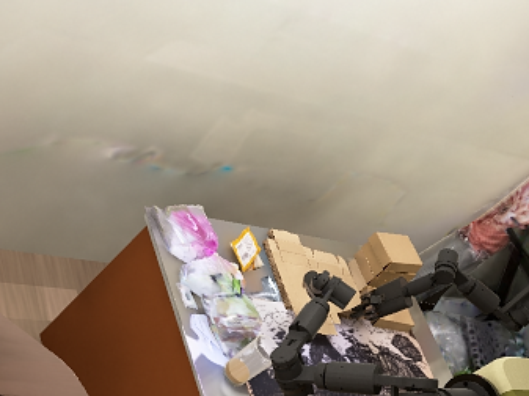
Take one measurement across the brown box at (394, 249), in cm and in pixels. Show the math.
Real size ≈ 15.8 cm
Endpoints: (385, 232), (406, 273)
Size in pixels = sqrt((406 - 385)^2 + (273 - 232)^2) = 46 px
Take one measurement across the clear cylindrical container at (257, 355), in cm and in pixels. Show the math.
Real size ≈ 16.4 cm
Endpoints: (227, 380), (274, 342)
Size in pixels = sqrt((274 - 227)^2 + (380 - 342)^2) = 60 px
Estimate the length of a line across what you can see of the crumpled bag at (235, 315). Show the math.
Real size ≈ 14.4 cm
Endpoints: (211, 329), (254, 305)
Size in pixels = sqrt((254 - 211)^2 + (329 - 305)^2) = 49 px
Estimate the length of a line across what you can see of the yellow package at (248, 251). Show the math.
Real size ≈ 10.4 cm
Endpoints: (241, 234), (254, 264)
Size in pixels = sqrt((254 - 241)^2 + (264 - 234)^2) = 33 px
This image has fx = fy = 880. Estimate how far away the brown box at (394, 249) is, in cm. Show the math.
Distance from the camera = focal length * real size / size in pixels = 880 * 15.8 / 46 = 302.3 cm
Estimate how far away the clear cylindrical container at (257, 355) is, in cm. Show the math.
Distance from the camera = focal length * real size / size in pixels = 880 * 16.4 / 60 = 240.5 cm
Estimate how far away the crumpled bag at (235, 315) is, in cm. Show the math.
Distance from the camera = focal length * real size / size in pixels = 880 * 14.4 / 49 = 258.6 cm
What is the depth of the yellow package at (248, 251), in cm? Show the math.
Distance from the camera = focal length * real size / size in pixels = 880 * 10.4 / 33 = 277.3 cm
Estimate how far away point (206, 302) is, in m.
2.48
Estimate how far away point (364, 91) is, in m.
2.99
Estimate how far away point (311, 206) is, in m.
3.55
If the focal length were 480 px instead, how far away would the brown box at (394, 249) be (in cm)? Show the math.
Distance from the camera = focal length * real size / size in pixels = 480 * 15.8 / 46 = 164.9 cm
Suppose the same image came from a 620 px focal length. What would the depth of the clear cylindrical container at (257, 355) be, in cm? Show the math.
Distance from the camera = focal length * real size / size in pixels = 620 * 16.4 / 60 = 169.5 cm
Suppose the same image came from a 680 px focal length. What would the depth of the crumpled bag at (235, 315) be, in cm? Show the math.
Distance from the camera = focal length * real size / size in pixels = 680 * 14.4 / 49 = 199.8 cm
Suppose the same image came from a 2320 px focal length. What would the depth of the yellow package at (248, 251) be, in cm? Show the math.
Distance from the camera = focal length * real size / size in pixels = 2320 * 10.4 / 33 = 731.2 cm
